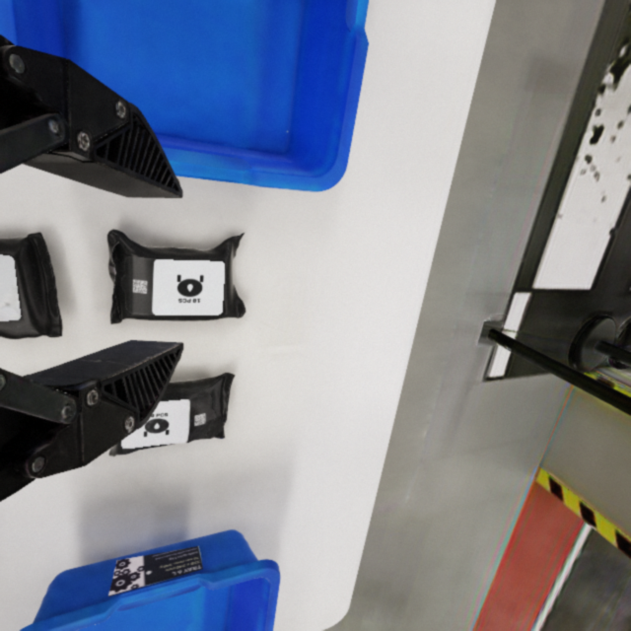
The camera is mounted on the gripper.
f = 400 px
### Distance between the point at (x=243, y=423) and the black package at (x=159, y=286) please
About 8.3 inches

### is the black package at (x=159, y=286) more distant from the lens than the point at (x=529, y=95)
Answer yes or no.
No

### quick q: the point at (x=146, y=455) farther from cam than the point at (x=84, y=326)? Answer yes or no.
Yes

### Which one is more in the foreground, the point at (x=526, y=144) or the point at (x=114, y=185)?
The point at (x=114, y=185)

### What's the camera depth reading for the point at (x=243, y=423)?
About 19.4 inches

### For this image, determine the depth of the point at (x=141, y=332).
About 15.8 inches

